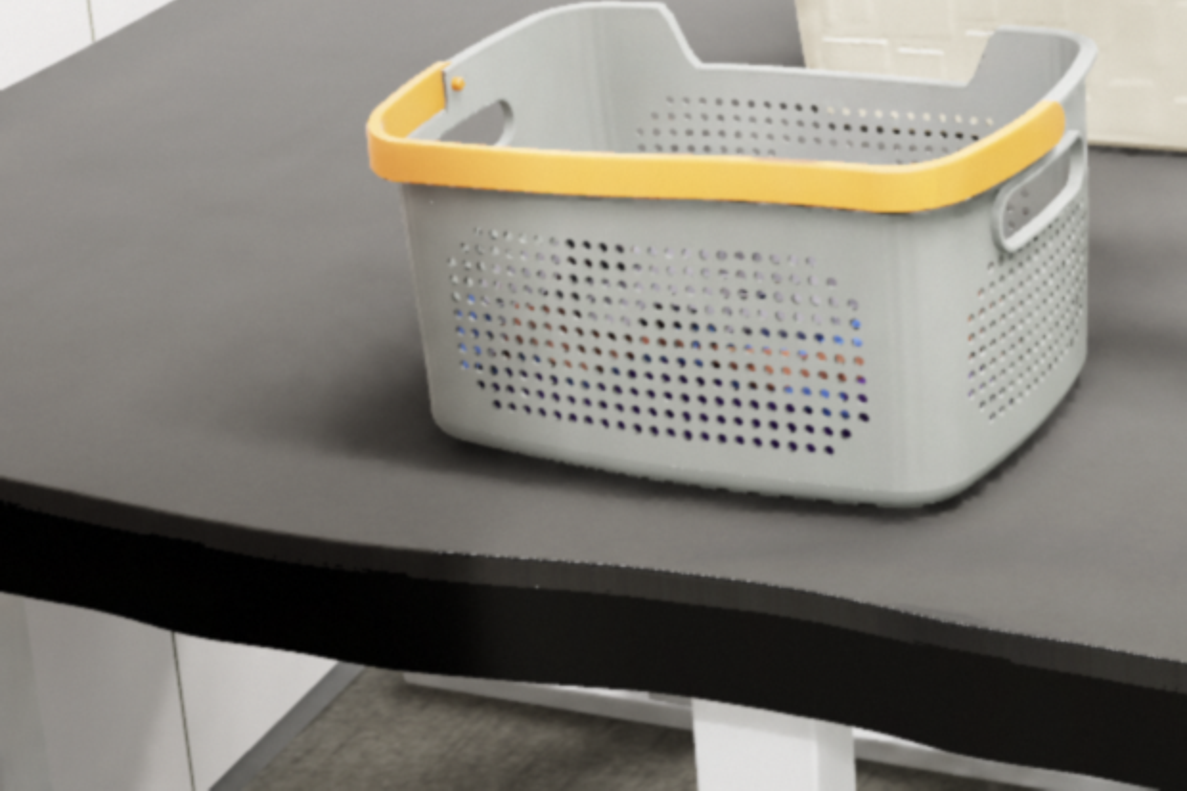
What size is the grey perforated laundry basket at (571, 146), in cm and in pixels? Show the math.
True size ~ 37.9 cm
Edges: (403, 231), (1087, 274)
Apparent size = sqrt((1087 - 403)**2 + (274 - 231)**2) = 685 px
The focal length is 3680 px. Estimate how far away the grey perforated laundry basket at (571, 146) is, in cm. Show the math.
Distance = focal length * true size / apparent size = 3680 * 37.9 / 685 = 203.6 cm
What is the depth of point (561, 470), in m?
2.05
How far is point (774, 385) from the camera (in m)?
1.95
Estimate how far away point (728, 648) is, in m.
1.93
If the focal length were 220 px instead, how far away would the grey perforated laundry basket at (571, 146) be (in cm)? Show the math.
Distance = focal length * true size / apparent size = 220 * 37.9 / 685 = 12.2 cm
